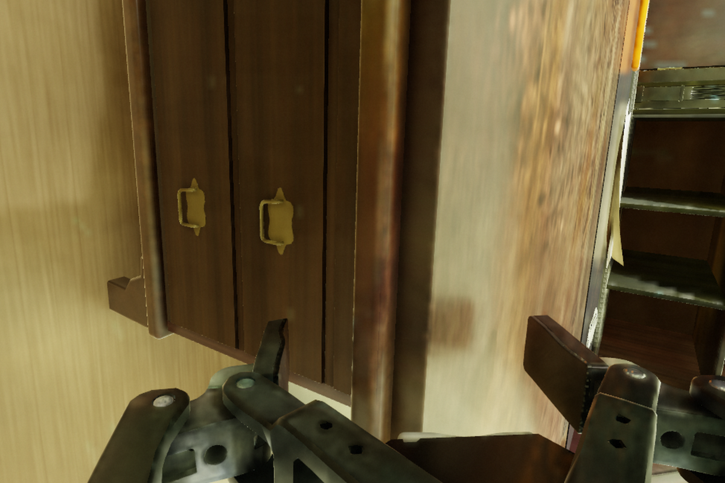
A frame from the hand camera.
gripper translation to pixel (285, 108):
left by 75 mm, then up by 101 mm, then forward by 411 mm
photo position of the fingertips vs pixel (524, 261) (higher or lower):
lower
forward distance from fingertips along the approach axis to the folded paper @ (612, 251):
322 mm
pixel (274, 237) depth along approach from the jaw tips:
421 mm
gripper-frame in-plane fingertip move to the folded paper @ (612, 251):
right by 306 mm, then down by 63 mm
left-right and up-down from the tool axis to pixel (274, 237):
left by 96 mm, then down by 66 mm
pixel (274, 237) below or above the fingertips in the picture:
above
